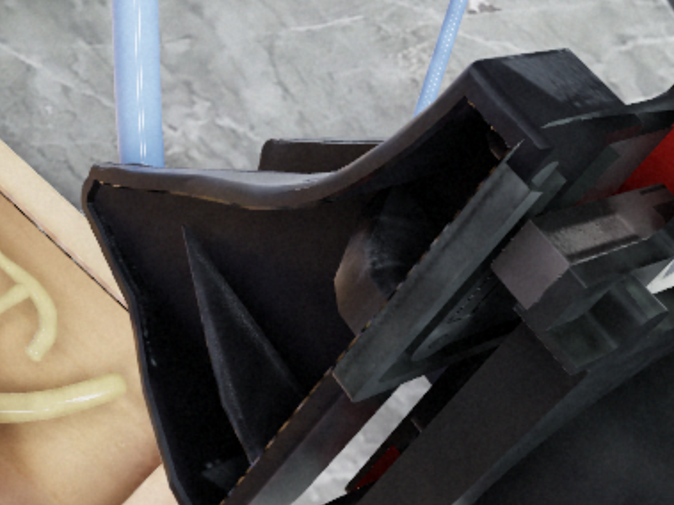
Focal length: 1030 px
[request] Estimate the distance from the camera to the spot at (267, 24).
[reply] 42.5 cm
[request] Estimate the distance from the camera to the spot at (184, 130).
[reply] 40.7 cm
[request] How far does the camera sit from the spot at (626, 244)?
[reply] 12.6 cm
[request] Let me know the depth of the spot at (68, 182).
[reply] 39.4 cm
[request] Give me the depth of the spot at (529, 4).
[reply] 44.5 cm
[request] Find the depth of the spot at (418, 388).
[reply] 39.2 cm
